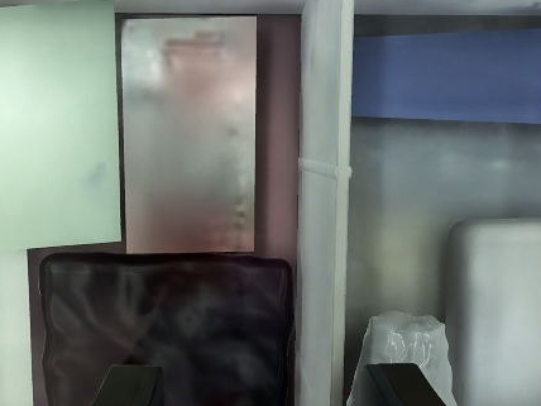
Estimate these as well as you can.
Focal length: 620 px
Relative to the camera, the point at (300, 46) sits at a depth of 129 millimeters.
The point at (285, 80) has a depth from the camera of 128 millimeters.
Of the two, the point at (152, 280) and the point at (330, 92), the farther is the point at (152, 280).
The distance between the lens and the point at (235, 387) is 124 millimeters.
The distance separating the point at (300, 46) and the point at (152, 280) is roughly 56 millimeters.
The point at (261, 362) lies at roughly 125 millimeters from the camera.
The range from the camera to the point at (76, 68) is 118 millimeters.
